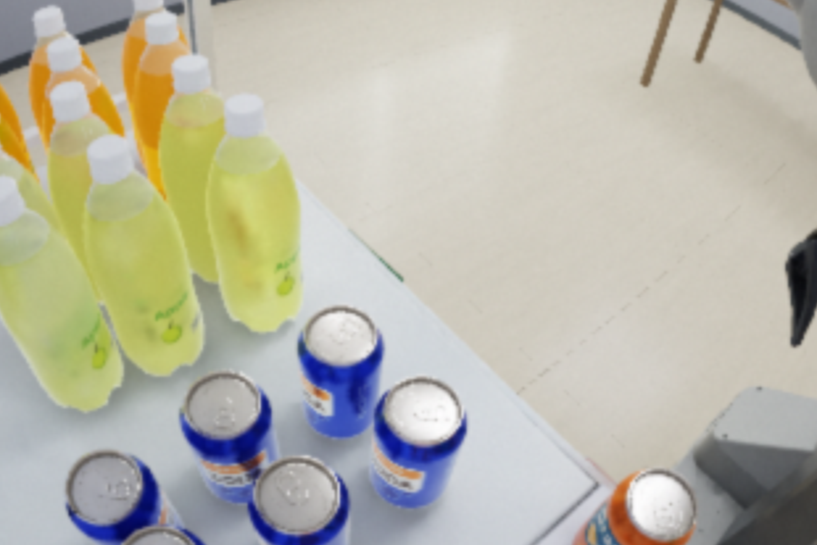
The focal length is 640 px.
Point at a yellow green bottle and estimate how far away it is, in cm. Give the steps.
Pixel: (235, 198)
Endpoints: (205, 215), (300, 211)
Size in the image = sqrt((300 - 205)^2 + (215 - 211)^2) = 95 px
True size ≈ 7.7 cm
Depth = focal length * true size / size in the image = 640 * 7.7 / 95 = 51.9 cm
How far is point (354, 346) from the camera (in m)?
0.457
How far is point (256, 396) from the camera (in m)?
0.419
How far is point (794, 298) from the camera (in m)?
0.434
